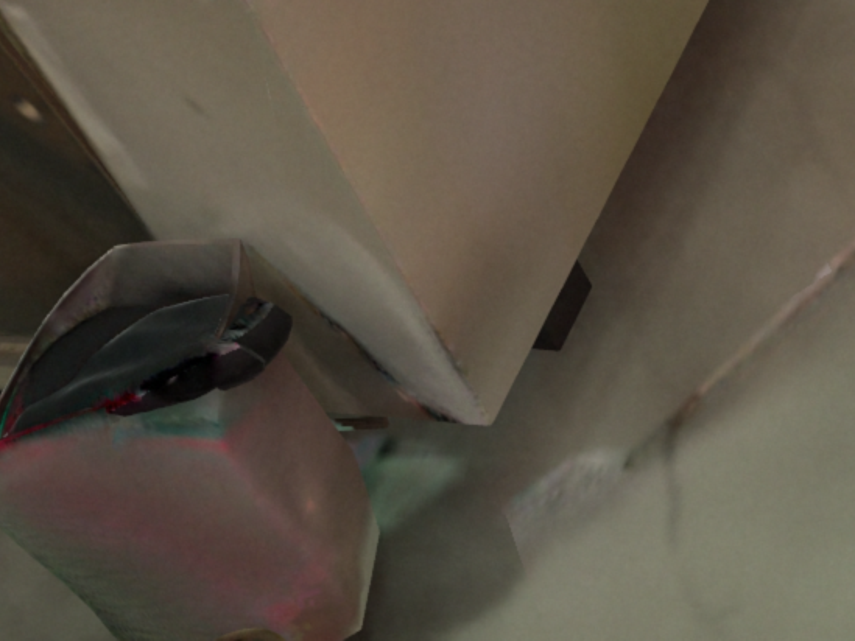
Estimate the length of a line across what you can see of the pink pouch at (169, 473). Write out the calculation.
Physical size: about 19.6 cm
Edge pixels: (24, 550), (314, 398)
Size in pixels = sqrt((314 - 24)^2 + (550 - 398)^2) = 327 px
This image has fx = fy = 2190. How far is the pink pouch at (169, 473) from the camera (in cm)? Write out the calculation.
Distance from the camera = focal length * physical size / size in pixels = 2190 * 19.6 / 327 = 131.3 cm
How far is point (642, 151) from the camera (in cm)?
159.9
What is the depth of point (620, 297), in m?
1.505
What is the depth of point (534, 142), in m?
1.339
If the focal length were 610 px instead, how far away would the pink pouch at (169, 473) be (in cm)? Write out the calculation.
Distance from the camera = focal length * physical size / size in pixels = 610 * 19.6 / 327 = 36.6 cm
